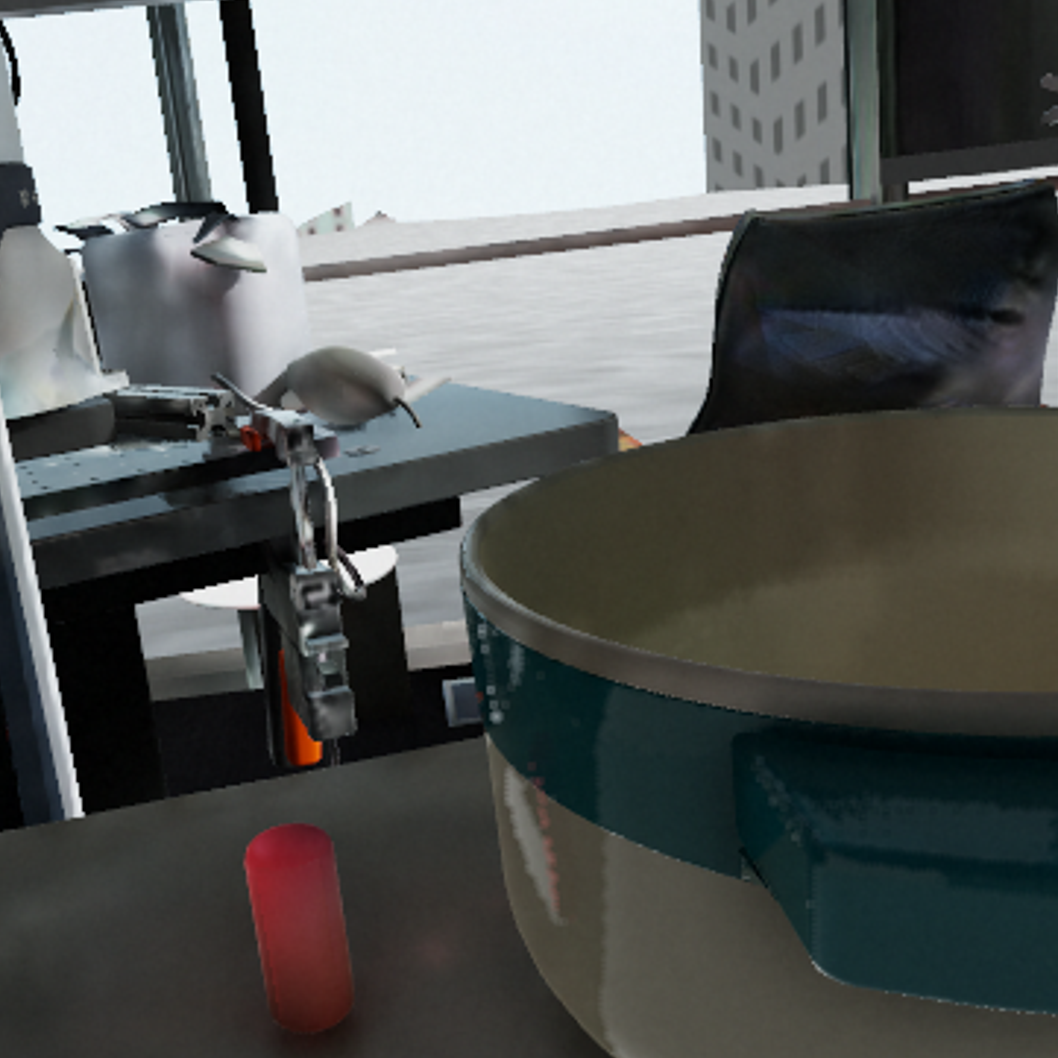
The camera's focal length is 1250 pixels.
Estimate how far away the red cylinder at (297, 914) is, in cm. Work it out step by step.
Actual size ~ 2.7 cm
Endpoints: (284, 824), (316, 1031)
Size in the image = sqrt((316 - 284)**2 + (1031 - 824)**2) = 209 px
Depth = focal length * actual size / size in the image = 1250 * 2.7 / 209 = 16.1 cm
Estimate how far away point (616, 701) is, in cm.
12.3
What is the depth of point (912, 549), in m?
0.217
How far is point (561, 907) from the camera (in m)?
0.143
